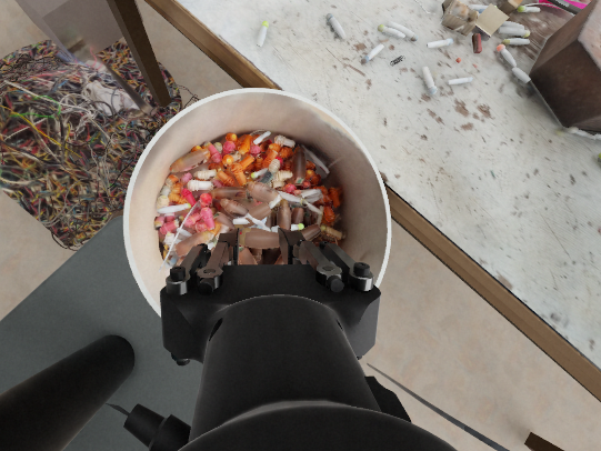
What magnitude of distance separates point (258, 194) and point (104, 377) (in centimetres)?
57.4

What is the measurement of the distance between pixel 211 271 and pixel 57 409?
1.640 ft

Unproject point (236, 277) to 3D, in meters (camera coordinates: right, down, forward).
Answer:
(-0.032, 0.023, 0.128)

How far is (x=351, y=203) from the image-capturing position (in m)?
0.262

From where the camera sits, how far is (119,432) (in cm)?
67.4

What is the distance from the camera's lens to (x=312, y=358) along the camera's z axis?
6.9 centimetres

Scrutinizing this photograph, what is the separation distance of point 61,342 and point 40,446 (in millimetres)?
415

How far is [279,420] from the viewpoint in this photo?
1.69 inches

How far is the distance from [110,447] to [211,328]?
0.880 m

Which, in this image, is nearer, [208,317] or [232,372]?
[232,372]

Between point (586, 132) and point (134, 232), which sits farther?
point (586, 132)

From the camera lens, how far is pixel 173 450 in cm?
6.5

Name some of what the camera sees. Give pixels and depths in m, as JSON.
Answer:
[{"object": "brown hexagonal container", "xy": [593, 57], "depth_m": 0.251}]

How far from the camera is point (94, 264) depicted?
2.281ft

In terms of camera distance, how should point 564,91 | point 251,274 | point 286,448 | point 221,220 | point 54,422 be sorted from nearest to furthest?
point 286,448, point 251,274, point 221,220, point 564,91, point 54,422

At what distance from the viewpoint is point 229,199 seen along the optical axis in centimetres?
24.4

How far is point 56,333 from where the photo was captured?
65.5cm

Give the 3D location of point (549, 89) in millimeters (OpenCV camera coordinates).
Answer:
(218, -127, 286)
